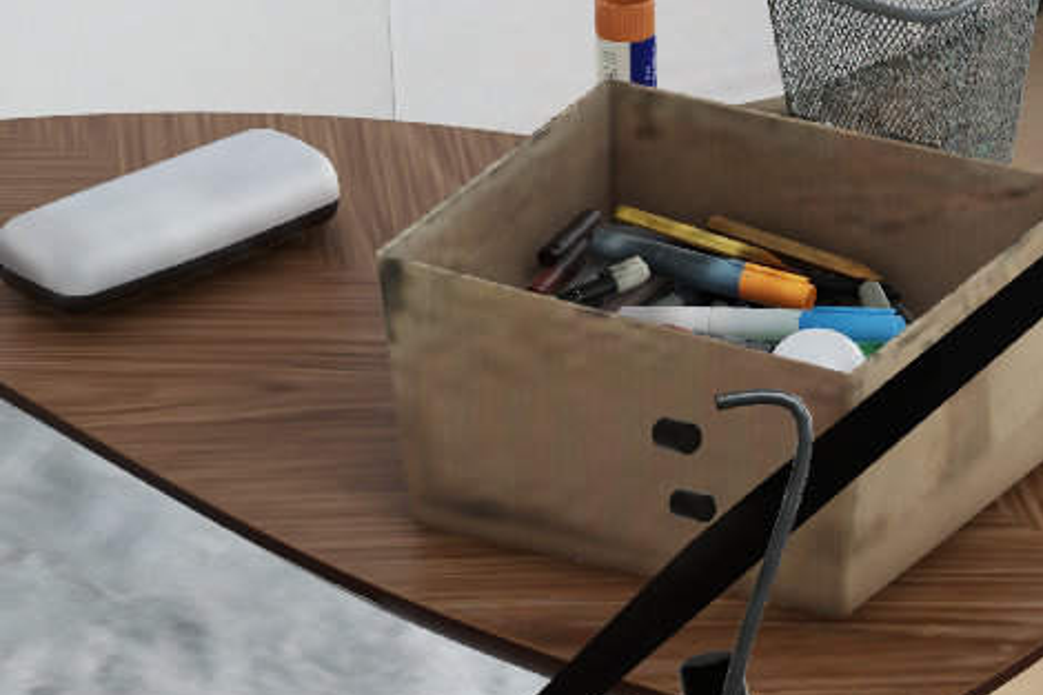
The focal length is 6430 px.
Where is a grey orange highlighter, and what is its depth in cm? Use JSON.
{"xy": [717, 269], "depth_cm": 267.0}
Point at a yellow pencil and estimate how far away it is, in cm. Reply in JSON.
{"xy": [671, 227], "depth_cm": 269.8}
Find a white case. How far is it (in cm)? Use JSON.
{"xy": [200, 196], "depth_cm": 278.0}
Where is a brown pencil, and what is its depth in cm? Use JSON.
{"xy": [833, 265], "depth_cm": 267.7}
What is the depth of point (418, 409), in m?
2.56
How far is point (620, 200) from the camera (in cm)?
274.1
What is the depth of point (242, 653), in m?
3.50
